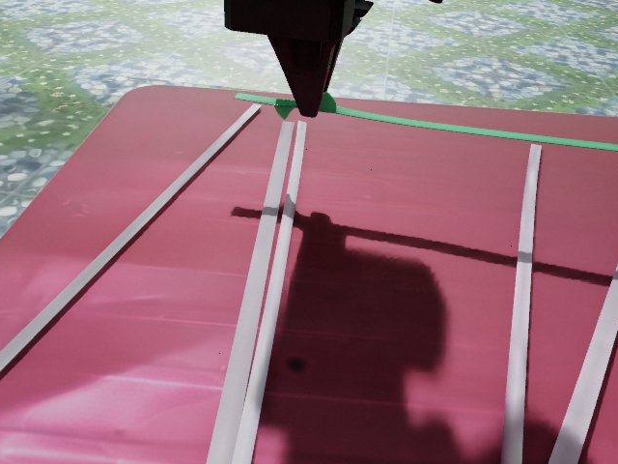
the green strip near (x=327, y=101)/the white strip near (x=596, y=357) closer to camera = the white strip
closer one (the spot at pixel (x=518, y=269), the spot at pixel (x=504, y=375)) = the spot at pixel (x=504, y=375)
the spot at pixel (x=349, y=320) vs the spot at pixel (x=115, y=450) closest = the spot at pixel (x=115, y=450)
